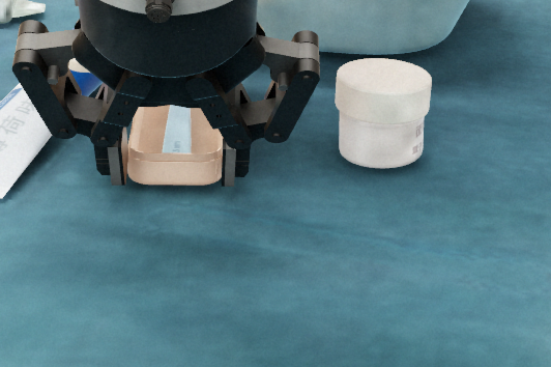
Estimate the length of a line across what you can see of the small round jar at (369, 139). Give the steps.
Physical size ≈ 4.8 cm
Edge pixels: (338, 138), (423, 143)
Size in the image = √((423 - 338)² + (143 - 138)²) = 85 px
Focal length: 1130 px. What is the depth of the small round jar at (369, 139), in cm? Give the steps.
Distance = focal length · physical size / size in the image = 1130 · 4.8 / 85 = 63.8 cm
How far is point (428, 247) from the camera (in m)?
0.559
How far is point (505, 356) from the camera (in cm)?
47.9
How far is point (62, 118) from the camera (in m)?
0.526
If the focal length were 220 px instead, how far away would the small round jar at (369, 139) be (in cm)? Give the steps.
Distance = focal length · physical size / size in the image = 220 · 4.8 / 85 = 12.4 cm
